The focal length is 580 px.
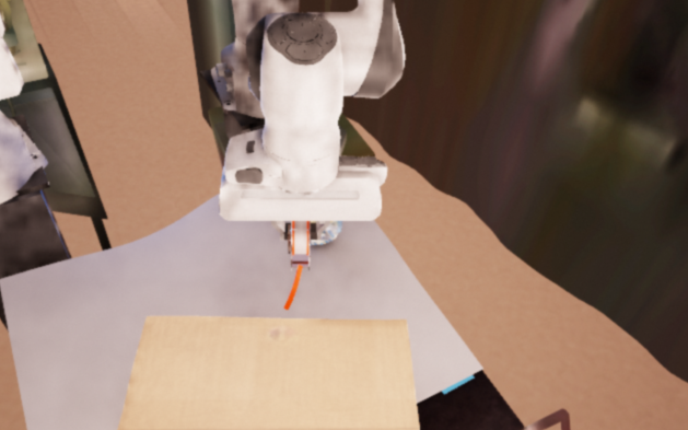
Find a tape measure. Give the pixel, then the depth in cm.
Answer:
[301,247], 74.8 cm

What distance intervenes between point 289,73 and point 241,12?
0.460m

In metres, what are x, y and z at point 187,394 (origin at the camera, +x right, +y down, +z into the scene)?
(-0.151, 0.173, 0.565)

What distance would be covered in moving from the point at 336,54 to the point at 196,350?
1.084 ft

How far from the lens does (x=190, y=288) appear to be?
0.808 m

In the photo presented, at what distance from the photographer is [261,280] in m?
0.824

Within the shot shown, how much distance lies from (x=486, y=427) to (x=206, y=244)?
18.12 inches

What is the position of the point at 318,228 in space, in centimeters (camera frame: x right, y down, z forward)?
(-3.3, 1.7, 76.2)

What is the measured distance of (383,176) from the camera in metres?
0.707

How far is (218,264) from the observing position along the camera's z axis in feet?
2.757

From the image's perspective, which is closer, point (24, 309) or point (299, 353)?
point (299, 353)

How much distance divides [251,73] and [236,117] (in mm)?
448

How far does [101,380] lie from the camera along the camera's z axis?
0.705m

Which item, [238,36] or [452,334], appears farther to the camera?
[238,36]

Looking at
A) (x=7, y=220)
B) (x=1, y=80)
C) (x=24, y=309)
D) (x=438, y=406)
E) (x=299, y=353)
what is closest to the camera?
(x=1, y=80)

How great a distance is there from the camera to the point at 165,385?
0.570 m

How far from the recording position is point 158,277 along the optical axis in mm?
818

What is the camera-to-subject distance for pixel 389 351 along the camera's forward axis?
61.0cm
